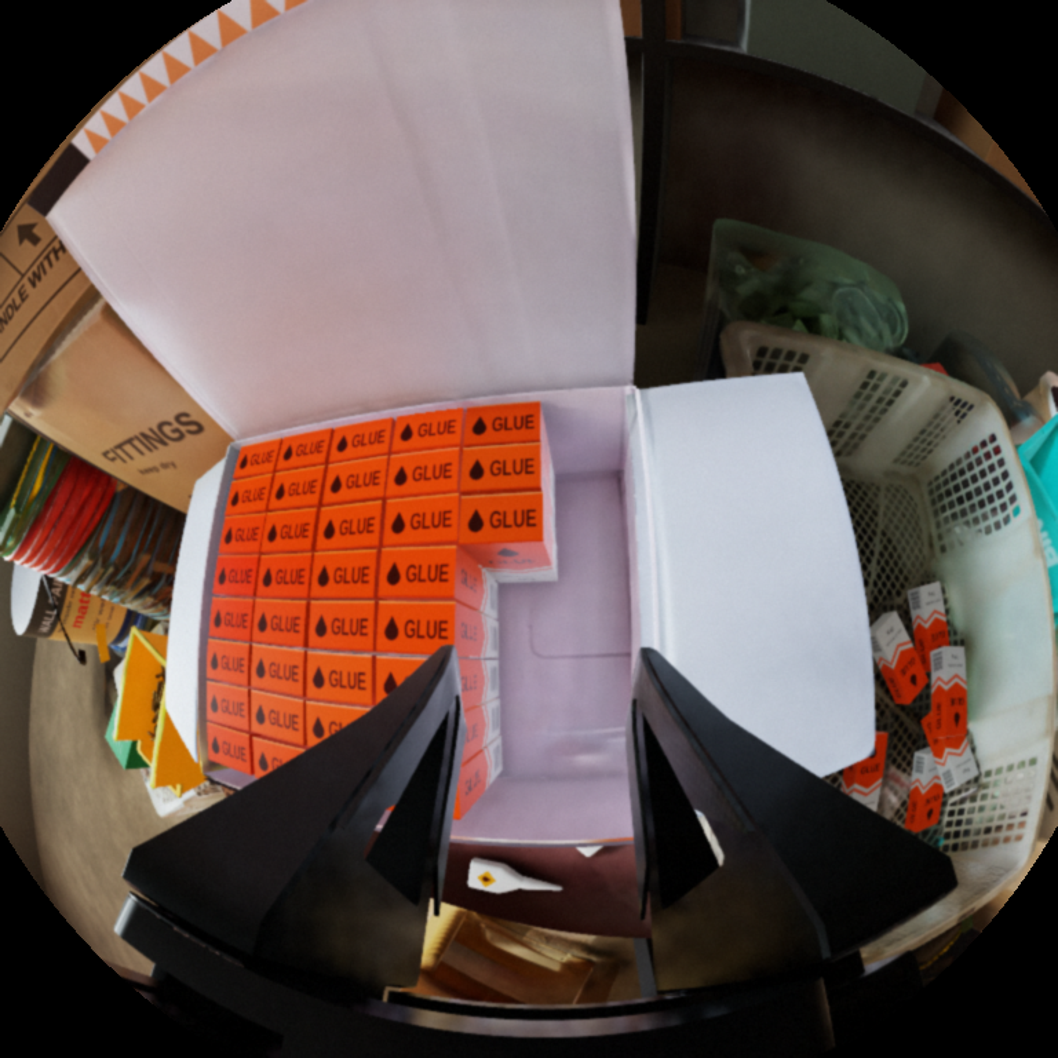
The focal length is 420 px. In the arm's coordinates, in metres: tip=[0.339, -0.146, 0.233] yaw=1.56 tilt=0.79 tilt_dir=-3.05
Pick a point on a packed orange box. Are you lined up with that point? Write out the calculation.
Packed orange box: pixel (324, 672)
Going straight down, the gripper lands at: (569, 664)
Gap right in the picture ≈ -0.110 m
Gap up in the picture ≈ -0.010 m
Picture right, in the arm's axes = (cos(yaw), sin(yaw)) = (cos(1.56), sin(1.56)) = (0.011, 1.000)
Picture up, in the arm's axes = (-sin(yaw), cos(yaw)) = (-1.000, 0.011)
Move = gap right × picture right + gap up × picture up = -0.110 × (0.011, 1.000) + (-0.010) × (-1.000, 0.011) = (0.009, -0.110) m
New position = tip + move = (0.339, -0.146) + (0.009, -0.110) = (0.348, -0.256) m
Length of the move = √(0.009² + (-0.110)²) = 0.110 m
Lined up (within 0.02 m)? 0.110 ≥ 0.02, so no
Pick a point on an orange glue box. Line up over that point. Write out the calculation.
Orange glue box: pixel (507, 526)
Going straight down, the gripper lands at: (569, 664)
Gap right in the picture ≈ -0.024 m
Gap up in the picture ≈ 0.060 m
Picture right, in the arm's axes = (cos(yaw), sin(yaw)) = (cos(1.56), sin(1.56)) = (0.011, 1.000)
Picture up, in the arm's axes = (-sin(yaw), cos(yaw)) = (-1.000, 0.011)
Move = gap right × picture right + gap up × picture up = -0.024 × (0.011, 1.000) + 0.060 × (-1.000, 0.011) = (-0.060, -0.023) m
New position = tip + move = (0.339, -0.146) + (-0.060, -0.023) = (0.279, -0.169) m
Length of the move = √((-0.060)² + (-0.023)²) = 0.064 m
Lined up to begin with (within 0.02 m)? 0.064 ≥ 0.02, so no
